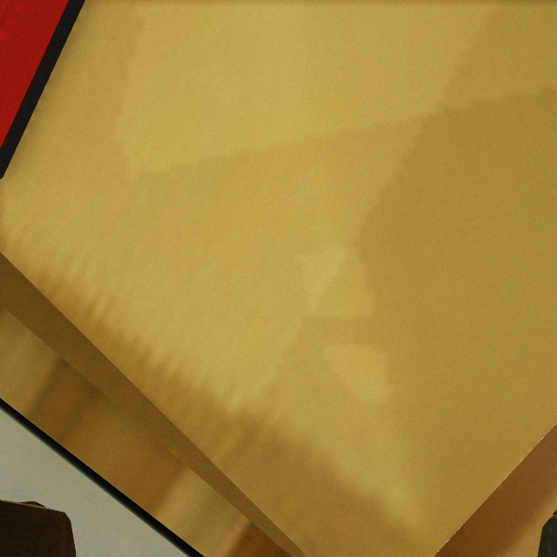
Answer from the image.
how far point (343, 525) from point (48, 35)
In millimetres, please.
134

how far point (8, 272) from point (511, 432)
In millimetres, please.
186

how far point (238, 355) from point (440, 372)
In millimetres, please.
46

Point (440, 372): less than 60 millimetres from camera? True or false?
False

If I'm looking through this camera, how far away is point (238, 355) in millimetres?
135

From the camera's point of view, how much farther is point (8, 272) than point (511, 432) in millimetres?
98

